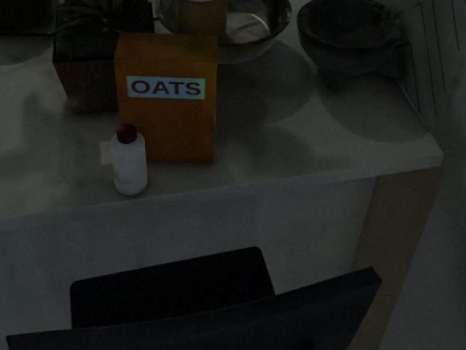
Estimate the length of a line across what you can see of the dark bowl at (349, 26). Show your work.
True span ≈ 19.0 cm
Edges: (303, 48), (402, 31)
Span in the image = sqrt((402 - 303)^2 + (48 - 31)^2) = 100 px
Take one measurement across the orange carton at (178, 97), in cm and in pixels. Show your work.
True span ≈ 14.7 cm
Edges: (117, 96), (215, 99)
Span in the image = sqrt((215 - 117)^2 + (99 - 96)^2) = 98 px
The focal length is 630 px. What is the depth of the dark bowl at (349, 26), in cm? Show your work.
Distance = focal length * true span / span in the image = 630 * 19.0 / 100 = 119.7 cm
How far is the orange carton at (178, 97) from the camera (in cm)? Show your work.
Distance = focal length * true span / span in the image = 630 * 14.7 / 98 = 94.5 cm
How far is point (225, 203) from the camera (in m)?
1.344
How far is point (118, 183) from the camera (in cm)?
98.1
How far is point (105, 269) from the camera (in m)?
1.378
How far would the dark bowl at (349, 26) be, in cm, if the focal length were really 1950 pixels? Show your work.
Distance = focal length * true span / span in the image = 1950 * 19.0 / 100 = 370.5 cm
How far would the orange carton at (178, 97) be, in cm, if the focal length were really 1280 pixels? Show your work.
Distance = focal length * true span / span in the image = 1280 * 14.7 / 98 = 192.0 cm
